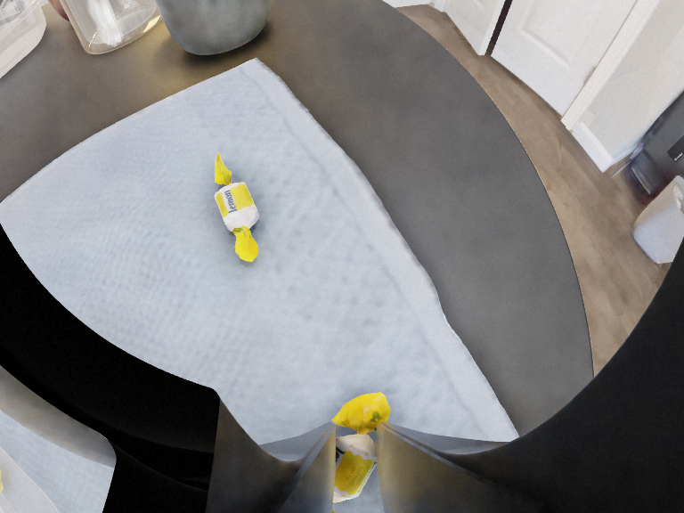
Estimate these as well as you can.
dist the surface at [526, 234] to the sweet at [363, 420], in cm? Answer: Around 12.2 centimetres.
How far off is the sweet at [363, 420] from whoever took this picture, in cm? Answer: Around 10.2 centimetres.
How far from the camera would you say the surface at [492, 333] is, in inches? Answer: Around 5.5 inches.
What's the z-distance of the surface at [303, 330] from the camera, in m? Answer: Around 0.135 metres.
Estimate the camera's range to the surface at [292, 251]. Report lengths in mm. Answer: Around 147 millimetres.
